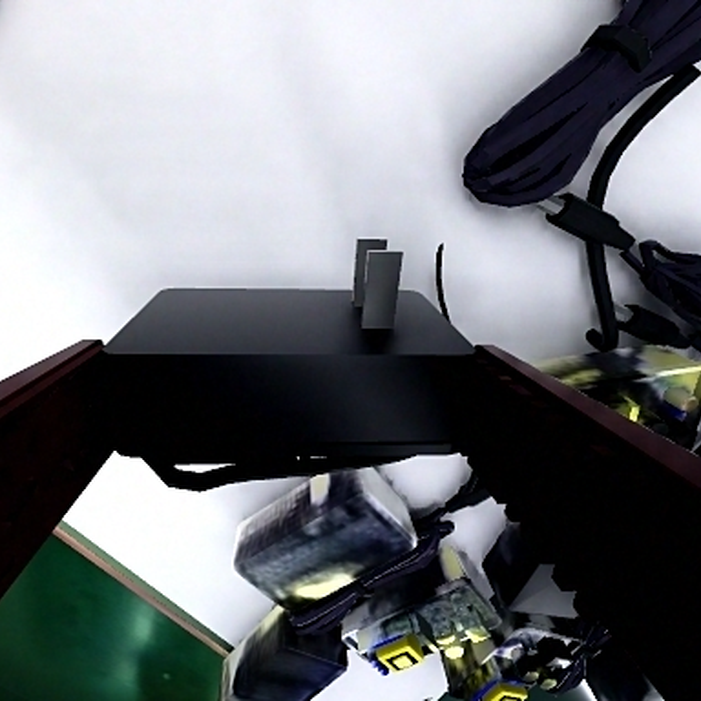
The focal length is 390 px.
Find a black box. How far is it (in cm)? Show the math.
Position in the image: (316, 387)
Edges: (104, 361), (470, 343)
Size in the image = sqrt((470 - 104)^2 + (361 - 343)^2) = 366 px
Real size ≈ 6.4 cm
Depth = focal length * real size / size in the image = 390 * 6.4 / 366 = 6.8 cm
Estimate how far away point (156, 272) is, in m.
0.128
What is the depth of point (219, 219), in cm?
12.2
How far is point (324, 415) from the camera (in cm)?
7.0
